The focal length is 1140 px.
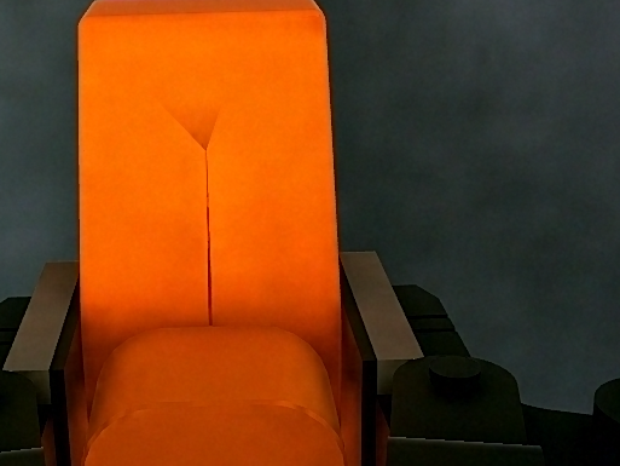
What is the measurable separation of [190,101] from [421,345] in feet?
0.132

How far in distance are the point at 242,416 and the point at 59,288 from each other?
3.6 cm

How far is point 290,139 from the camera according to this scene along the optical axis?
0.138 metres

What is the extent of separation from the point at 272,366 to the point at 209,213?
2.2 cm

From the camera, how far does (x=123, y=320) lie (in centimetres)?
13.3

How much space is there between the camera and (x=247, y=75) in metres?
0.140

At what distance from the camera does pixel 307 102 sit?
5.49 inches

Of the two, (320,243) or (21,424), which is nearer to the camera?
(21,424)

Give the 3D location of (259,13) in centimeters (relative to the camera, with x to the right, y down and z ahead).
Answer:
(-0.6, -2.7, 14.2)

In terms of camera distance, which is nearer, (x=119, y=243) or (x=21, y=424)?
(x=21, y=424)

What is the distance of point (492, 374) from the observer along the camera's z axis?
0.380ft

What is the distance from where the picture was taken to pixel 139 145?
5.39 inches

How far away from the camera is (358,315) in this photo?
0.132 meters

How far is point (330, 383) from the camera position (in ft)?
0.450

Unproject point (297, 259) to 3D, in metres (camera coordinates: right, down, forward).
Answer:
(-0.001, 0.003, 0.136)

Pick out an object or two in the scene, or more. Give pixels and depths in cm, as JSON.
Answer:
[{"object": "orange block", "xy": [209, 401], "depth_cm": 11.6}]
